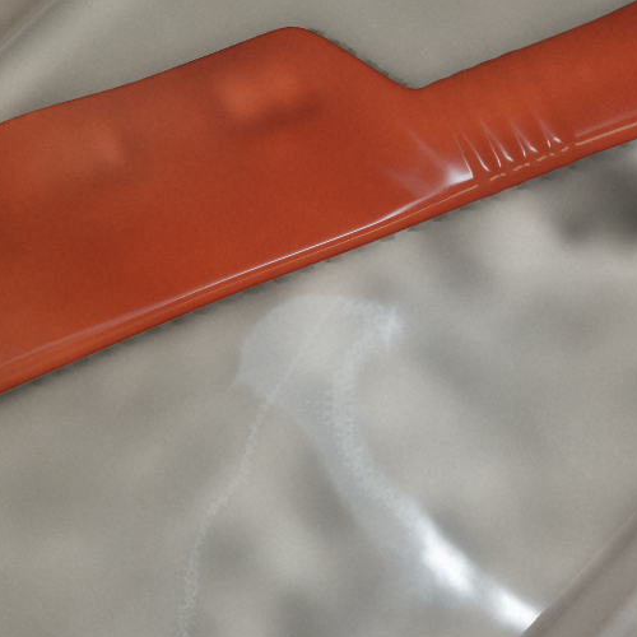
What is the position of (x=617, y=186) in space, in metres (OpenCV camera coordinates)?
(0.046, -0.020, 0.543)

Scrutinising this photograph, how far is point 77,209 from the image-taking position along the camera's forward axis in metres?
0.532

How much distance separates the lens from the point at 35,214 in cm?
53.1

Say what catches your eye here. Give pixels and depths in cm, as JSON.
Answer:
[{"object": "toy knife", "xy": [74, 238], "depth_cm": 53.0}]

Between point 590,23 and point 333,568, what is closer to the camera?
point 333,568

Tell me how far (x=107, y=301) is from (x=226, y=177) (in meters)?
0.028

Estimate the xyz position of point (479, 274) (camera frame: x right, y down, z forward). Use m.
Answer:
(0.025, -0.007, 0.535)

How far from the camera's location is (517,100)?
541 mm

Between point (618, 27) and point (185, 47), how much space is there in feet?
0.223

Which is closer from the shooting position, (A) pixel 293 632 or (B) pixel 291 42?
(A) pixel 293 632

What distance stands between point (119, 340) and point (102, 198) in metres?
0.023

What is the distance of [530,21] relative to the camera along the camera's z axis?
1.819 ft

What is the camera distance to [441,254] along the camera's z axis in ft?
1.757

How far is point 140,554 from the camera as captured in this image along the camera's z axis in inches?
20.23

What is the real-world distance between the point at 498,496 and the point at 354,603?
0.090 feet

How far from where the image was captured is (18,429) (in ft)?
1.711

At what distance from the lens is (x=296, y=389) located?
525mm
